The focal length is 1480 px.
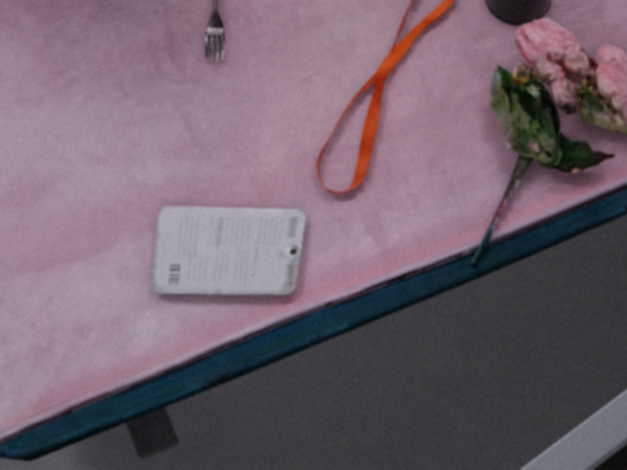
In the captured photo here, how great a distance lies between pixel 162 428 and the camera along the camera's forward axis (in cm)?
240.9

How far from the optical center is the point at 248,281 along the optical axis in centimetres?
176.4

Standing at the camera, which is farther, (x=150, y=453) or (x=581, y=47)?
(x=150, y=453)

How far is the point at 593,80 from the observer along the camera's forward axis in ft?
5.887

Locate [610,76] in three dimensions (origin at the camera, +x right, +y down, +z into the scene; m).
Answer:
(0.355, -0.190, 1.775)

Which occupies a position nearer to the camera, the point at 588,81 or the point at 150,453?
the point at 588,81

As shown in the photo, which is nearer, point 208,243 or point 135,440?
point 208,243

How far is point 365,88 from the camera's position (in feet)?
6.030

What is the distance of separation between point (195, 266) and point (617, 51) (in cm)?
57.5

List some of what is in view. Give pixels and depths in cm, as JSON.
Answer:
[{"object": "orange lanyard", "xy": [382, 73], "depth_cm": 184.4}, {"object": "white flat package", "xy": [188, 253], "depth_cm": 177.8}, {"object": "fork", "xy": [212, 33], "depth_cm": 187.7}]

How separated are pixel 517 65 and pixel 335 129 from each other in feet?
0.772

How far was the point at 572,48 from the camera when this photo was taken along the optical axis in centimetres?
178.5

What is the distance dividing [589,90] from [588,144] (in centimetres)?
6.5

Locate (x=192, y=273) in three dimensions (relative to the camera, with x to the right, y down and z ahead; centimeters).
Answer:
(-14.5, 4.6, 177.0)

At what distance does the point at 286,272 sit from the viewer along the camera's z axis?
1765 mm

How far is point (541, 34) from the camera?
1793mm

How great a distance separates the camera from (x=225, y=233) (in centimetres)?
178.3

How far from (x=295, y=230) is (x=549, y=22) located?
1.306ft
